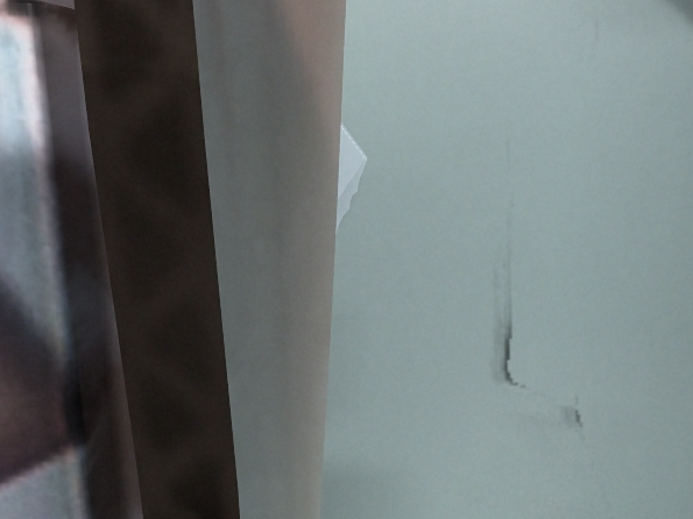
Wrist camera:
hey which is further back, the spot at pixel 465,418 or the spot at pixel 327,229
The spot at pixel 465,418.
Tell me how far into the scene the spot at pixel 640,352 sits, measured from the camera. No need to be exact.
29 cm.
Is the spot at pixel 619,418 less than 50 cm from the camera? Answer yes or no.
Yes.
At what distance from the camera does the spot at pixel 390,70 appear? No need to be exact.
27 cm.
How far does the spot at pixel 619,418 sit from the spot at pixel 640,352? No need to be exact.
3 cm.
Find the distance between the spot at pixel 631,425 and the camera. No need to be exact.
30 cm.
distance from the spot at pixel 631,425 to the spot at pixel 536,79? No need to be exact.
16 cm.
Could you estimate how far the spot at pixel 536,79 is from the camera? No need to be exact.
27 cm.
